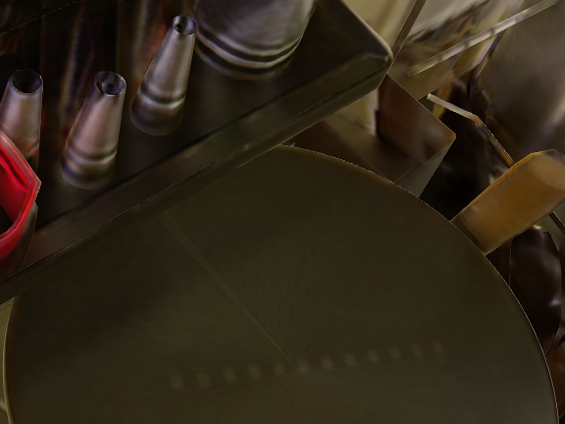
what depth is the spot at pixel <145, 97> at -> 52.8 cm
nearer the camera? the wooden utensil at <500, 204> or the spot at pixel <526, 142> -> The wooden utensil at <500, 204>
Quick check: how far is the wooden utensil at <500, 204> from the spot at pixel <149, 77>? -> 32.7 cm
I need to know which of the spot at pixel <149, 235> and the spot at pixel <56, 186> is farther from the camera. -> The spot at pixel <149, 235>
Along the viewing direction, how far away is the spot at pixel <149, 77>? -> 52.3 cm
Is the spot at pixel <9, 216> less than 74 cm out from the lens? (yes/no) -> Yes
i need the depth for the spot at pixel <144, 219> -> 51.6 cm
